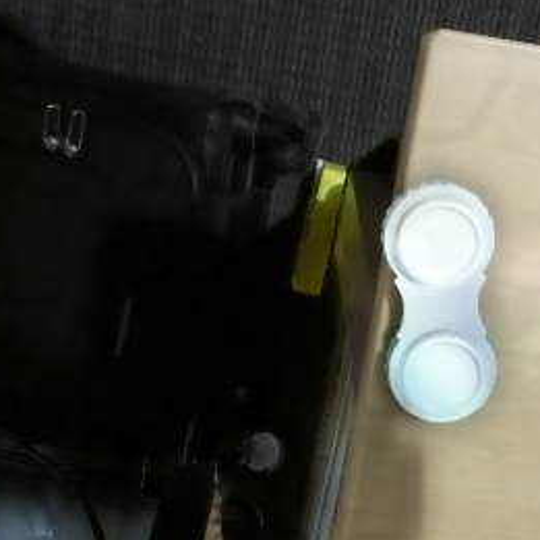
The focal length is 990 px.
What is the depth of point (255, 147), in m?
0.89
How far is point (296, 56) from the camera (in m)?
1.02
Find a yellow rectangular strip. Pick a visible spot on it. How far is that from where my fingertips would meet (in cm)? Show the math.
Where the fingertips would meet: at (478, 472), depth ≈ 16.8 cm
Yellow rectangular strip: at (321, 245), depth ≈ 101.8 cm
Ahead = object depth - fingertip depth = 101.8 - 16.8 = 85.0 cm
Right of the fingertips ≈ -4.2 cm
Down from the fingertips ≈ -5.6 cm
Total distance = √(ahead² + right² + down²) = √(85.0² + (-4.2)² + (-5.6)²) = 85.3 cm
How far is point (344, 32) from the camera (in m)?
1.02
